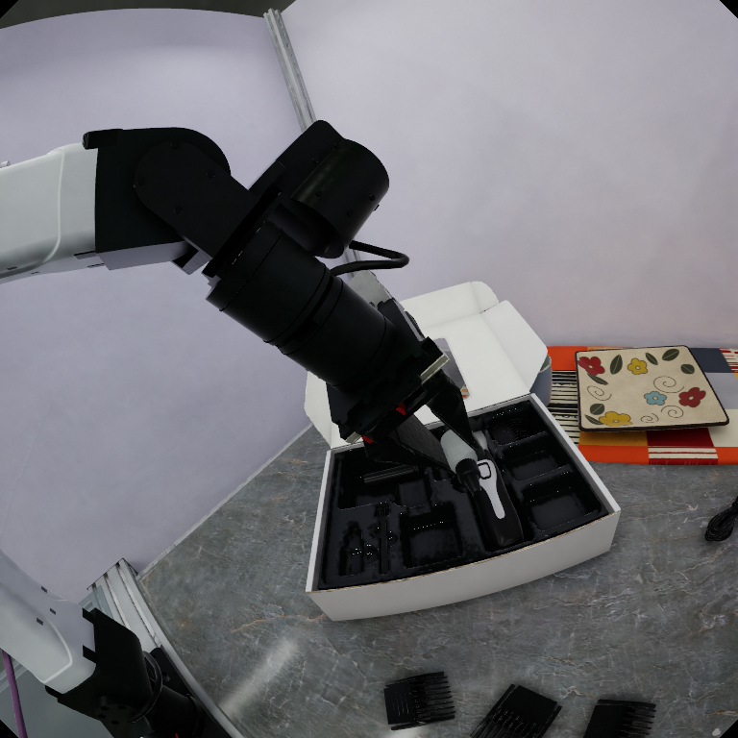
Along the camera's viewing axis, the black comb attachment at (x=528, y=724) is thirteen centimetres out.
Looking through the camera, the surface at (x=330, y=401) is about twenty-three centimetres away.
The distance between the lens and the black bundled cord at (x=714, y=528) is eighteen centimetres.
